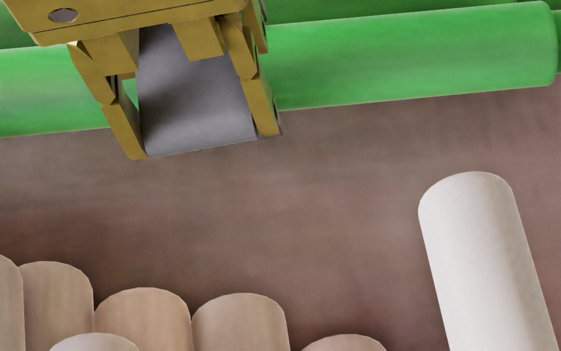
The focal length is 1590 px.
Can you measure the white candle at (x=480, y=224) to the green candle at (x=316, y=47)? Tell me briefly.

Close to 2.7 inches.

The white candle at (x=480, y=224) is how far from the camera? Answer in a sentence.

It's 14.4 inches away.

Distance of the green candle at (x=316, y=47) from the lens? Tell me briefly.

15.9 inches or so.

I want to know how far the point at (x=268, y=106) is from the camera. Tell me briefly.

12.9 inches.

